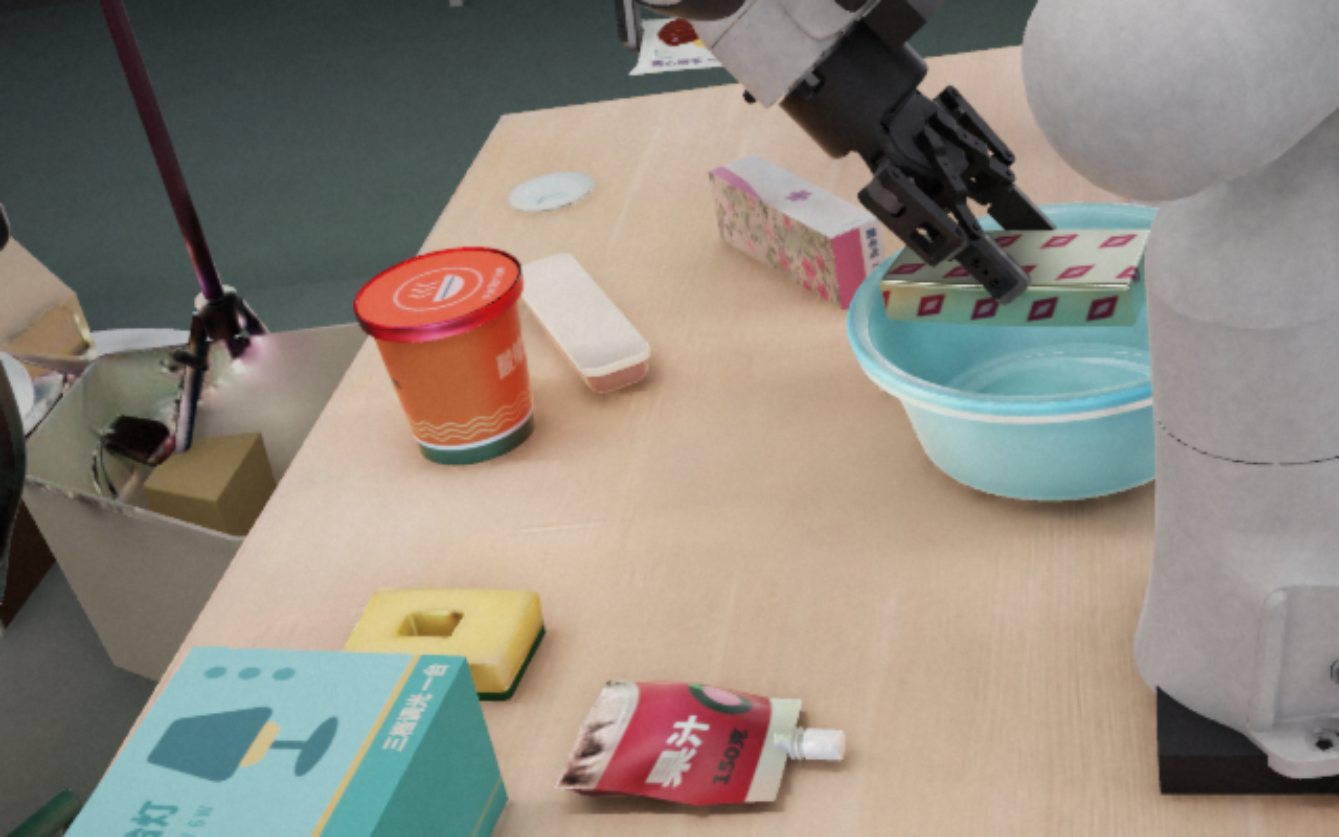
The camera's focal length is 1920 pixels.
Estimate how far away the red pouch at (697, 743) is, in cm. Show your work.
Actual span ≈ 11.4 cm
Endpoints: (577, 734), (803, 752)
Span in pixels = √((803 - 577)² + (752 - 734)²) = 227 px
Depth = focal length × actual span / span in pixels = 1920 × 11.4 / 227 = 96.4 cm
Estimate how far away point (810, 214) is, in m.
1.358
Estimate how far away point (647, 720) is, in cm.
95.8
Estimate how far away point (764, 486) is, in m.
1.173
